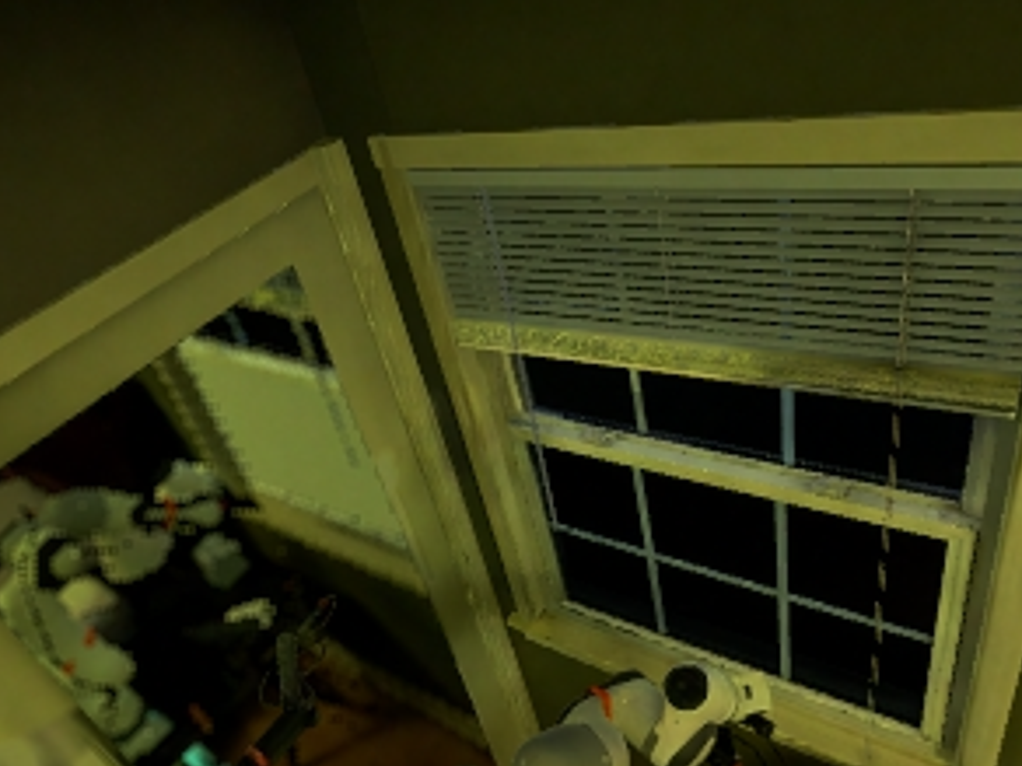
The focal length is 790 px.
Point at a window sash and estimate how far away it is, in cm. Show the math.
Location: (656, 529)
Opposite edges: (532, 519), (962, 632)
Size in the image = √((962 − 532)² + (632 − 519)²) = 445 px
Real size ≈ 82.7 cm
Depth = focal length × real size ÷ size in the image = 790 × 82.7 ÷ 445 = 146.8 cm
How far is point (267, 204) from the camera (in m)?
1.279
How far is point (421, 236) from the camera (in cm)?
139.8
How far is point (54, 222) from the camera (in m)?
1.051
